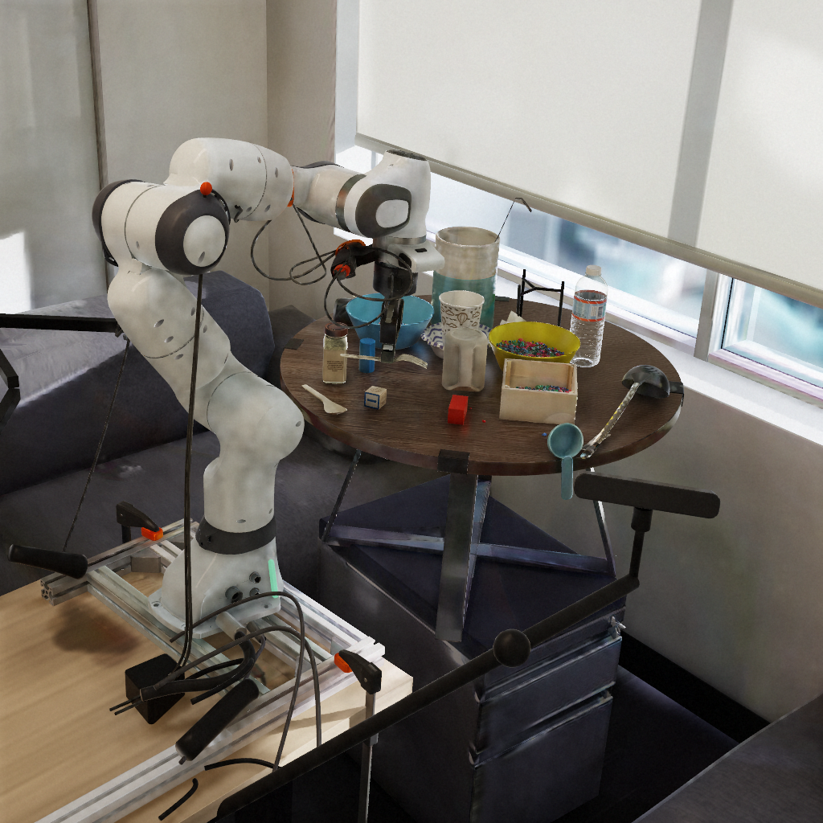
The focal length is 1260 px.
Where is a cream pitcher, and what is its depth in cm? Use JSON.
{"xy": [471, 368], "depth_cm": 226.5}
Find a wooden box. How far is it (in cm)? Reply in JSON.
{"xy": [527, 392], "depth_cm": 219.4}
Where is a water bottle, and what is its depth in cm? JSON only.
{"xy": [595, 313], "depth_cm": 238.8}
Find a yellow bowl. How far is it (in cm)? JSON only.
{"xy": [534, 343], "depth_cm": 246.4}
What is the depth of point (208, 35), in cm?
361.1
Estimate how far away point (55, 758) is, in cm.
176.7
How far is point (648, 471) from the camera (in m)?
3.013
